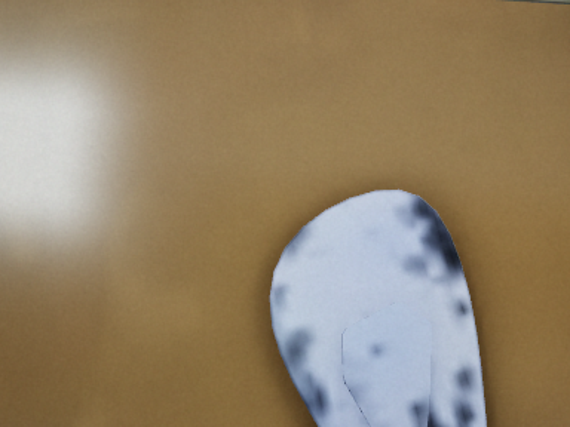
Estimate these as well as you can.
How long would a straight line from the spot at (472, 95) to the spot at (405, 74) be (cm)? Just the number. 1.8
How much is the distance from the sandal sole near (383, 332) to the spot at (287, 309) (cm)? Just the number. 2.4
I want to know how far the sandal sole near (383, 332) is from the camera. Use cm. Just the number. 20.3
